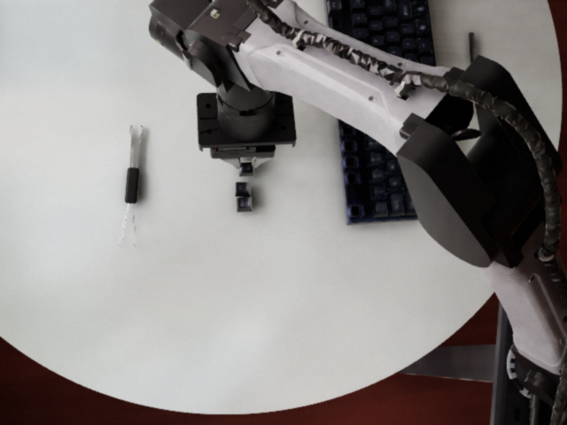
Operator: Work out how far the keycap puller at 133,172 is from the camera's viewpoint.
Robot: 84.8 cm
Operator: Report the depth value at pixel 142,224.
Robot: 84.8 cm
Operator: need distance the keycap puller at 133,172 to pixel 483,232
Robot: 46.2 cm
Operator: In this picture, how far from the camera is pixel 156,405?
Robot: 81.1 cm
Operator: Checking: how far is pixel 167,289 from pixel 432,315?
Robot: 30.2 cm
